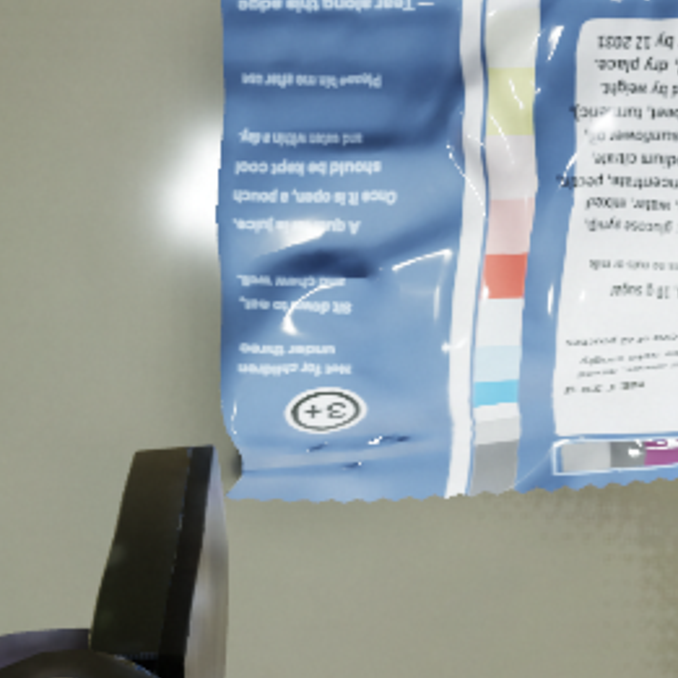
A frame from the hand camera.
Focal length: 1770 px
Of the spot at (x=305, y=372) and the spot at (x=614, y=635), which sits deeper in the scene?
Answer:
spot at (x=614, y=635)
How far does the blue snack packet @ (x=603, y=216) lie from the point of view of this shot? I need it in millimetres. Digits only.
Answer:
200
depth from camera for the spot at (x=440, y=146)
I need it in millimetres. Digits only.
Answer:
195
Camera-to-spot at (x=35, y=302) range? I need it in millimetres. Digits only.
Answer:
220
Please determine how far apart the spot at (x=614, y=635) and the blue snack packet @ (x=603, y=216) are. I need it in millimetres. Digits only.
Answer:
79
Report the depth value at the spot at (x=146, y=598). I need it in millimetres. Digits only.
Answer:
129
